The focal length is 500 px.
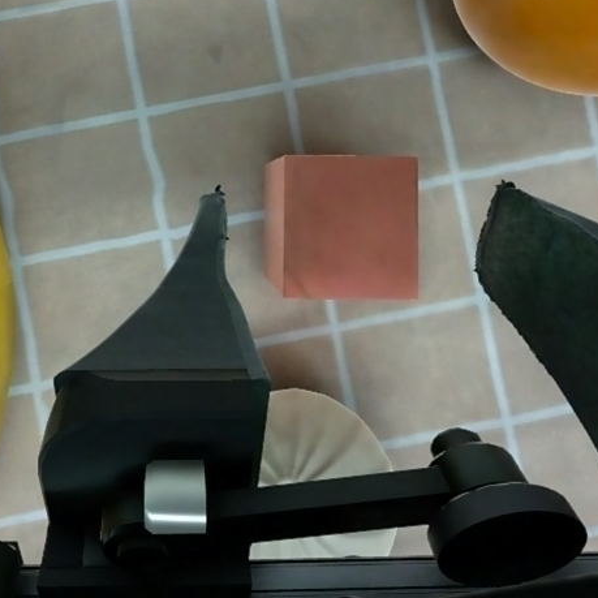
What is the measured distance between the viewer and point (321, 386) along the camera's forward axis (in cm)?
17.7

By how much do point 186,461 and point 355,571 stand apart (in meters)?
0.027

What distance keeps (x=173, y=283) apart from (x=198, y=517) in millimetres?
36

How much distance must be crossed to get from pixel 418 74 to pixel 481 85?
0.021 meters

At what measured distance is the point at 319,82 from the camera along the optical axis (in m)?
0.155

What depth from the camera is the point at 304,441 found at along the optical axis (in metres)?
0.144

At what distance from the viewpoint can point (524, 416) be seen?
0.195 m

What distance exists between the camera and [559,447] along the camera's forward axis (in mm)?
199

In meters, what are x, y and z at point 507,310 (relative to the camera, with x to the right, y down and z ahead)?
(0.044, -0.001, 0.134)

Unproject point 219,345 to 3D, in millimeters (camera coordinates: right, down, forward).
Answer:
(-10, 5, 63)

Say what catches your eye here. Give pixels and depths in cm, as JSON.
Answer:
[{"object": "coral cube", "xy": [319, 203], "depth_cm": 12.9}]

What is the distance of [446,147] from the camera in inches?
6.70

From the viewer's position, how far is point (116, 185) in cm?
14.6

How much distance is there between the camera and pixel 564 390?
0.124 m
